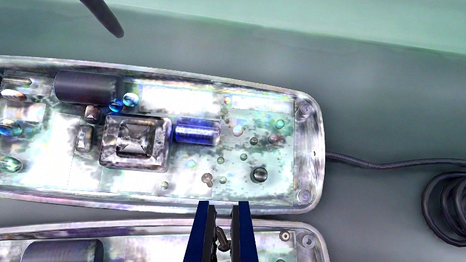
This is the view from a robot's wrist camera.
**Question:** In this image, how far are the gripper's fingertips from the thin dark cable located at 366,165?
**Answer:** 4.0 inches

**Question:** Forward distance along the gripper's axis, fingertips to the bundled black cable located at 460,195?
**Answer:** 1.6 inches

**Question:** Need the left-right offset of the bundled black cable located at 460,195 wrt the fingertips.
**Answer:** right by 4.7 inches

